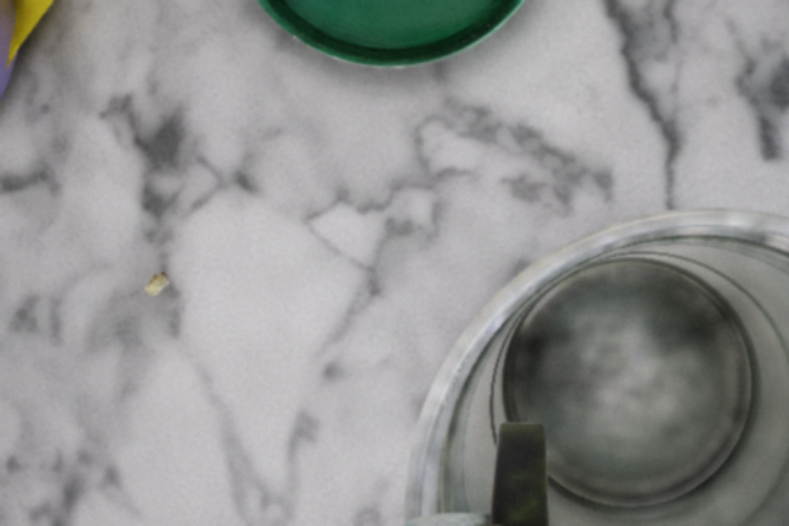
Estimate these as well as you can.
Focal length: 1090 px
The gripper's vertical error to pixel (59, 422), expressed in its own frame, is 40 mm down.
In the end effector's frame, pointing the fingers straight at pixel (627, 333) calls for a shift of 2 mm right and 13 mm down.
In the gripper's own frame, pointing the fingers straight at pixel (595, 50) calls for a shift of 7 mm left and 59 mm up.
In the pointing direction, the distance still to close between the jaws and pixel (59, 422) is 116 mm.
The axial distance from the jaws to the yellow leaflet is 128 mm.
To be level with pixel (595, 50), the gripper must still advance 135 mm.
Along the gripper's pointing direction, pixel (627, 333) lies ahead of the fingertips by 117 mm.
